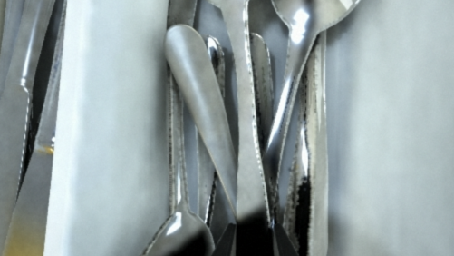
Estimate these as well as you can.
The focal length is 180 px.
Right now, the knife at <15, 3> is 13.4 cm from the gripper tips.
